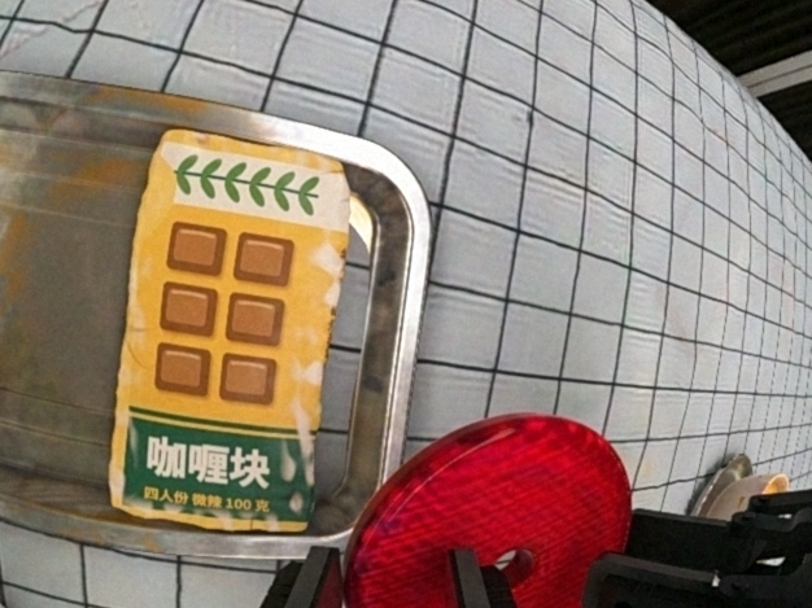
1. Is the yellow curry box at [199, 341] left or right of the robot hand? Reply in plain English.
My answer: left.
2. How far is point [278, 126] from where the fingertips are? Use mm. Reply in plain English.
About 171 mm straight-line.
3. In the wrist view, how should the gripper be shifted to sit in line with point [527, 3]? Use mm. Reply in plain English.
About 79 mm right and 259 mm up.
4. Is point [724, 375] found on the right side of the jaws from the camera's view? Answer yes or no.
Yes
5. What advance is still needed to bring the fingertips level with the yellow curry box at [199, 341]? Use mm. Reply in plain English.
Looks like 56 mm.
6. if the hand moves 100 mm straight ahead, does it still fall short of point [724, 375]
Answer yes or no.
Yes
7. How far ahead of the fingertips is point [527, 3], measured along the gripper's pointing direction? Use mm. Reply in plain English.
158 mm ahead.
